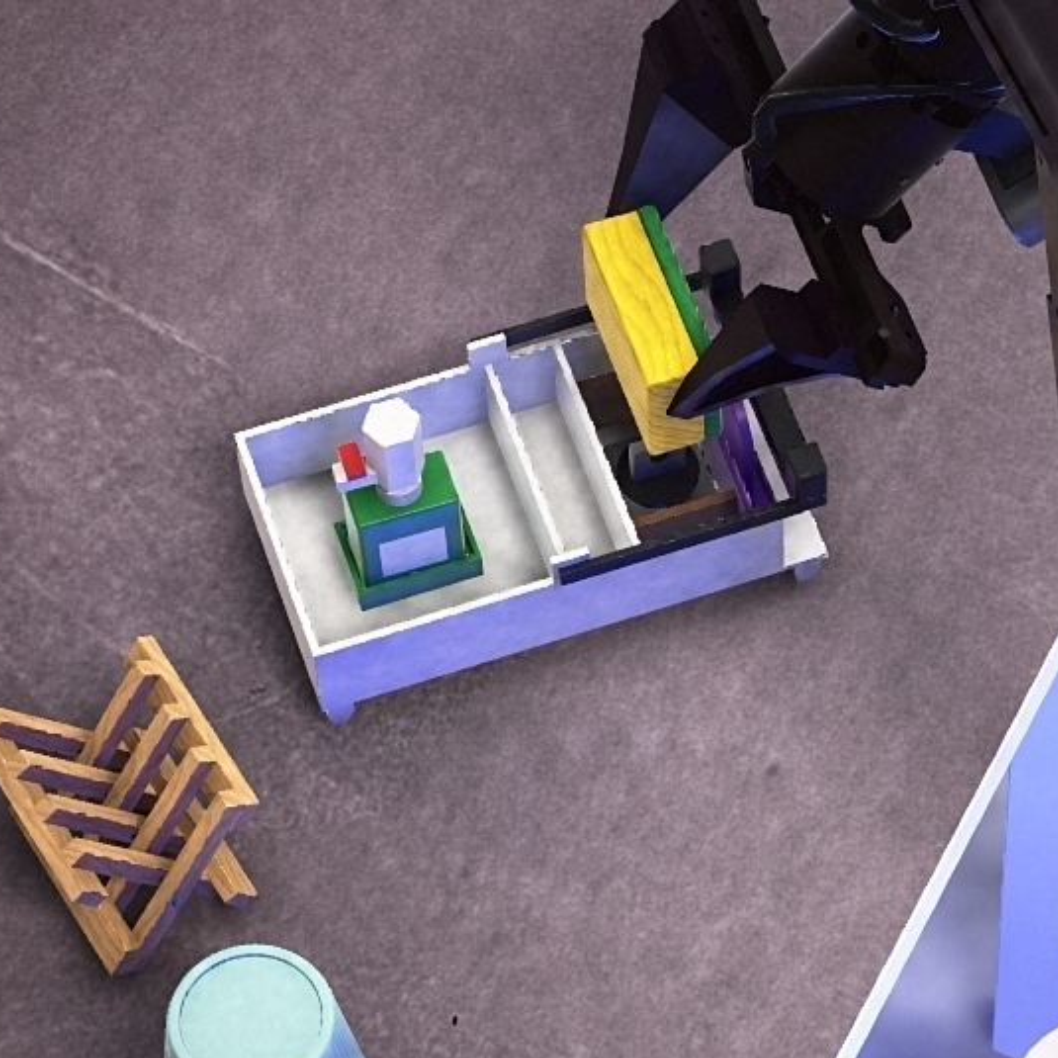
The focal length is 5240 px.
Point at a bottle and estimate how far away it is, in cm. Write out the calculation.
Position in the image: (414, 497)
Endpoints: (344, 503), (450, 470)
Span in pixels = sqrt((450 - 344)^2 + (503 - 470)^2) = 111 px
Physical span ≈ 3.9 cm
Distance from the camera = focal length * physical span / span in pixels = 5240 * 3.9 / 111 = 184.1 cm
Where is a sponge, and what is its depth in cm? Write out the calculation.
Position in the image: (637, 264)
Endpoints: (607, 218), (698, 442)
Span in pixels = sqrt((698 - 607)^2 + (442 - 218)^2) = 242 px
Physical span ≈ 8.4 cm
Distance from the camera = focal length * physical span / span in pixels = 5240 * 8.4 / 242 = 181.9 cm
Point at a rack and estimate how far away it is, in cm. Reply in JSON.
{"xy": [56, 853], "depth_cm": 176.7}
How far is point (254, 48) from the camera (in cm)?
202.9
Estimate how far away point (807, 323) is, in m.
1.737
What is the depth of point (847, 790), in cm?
185.4
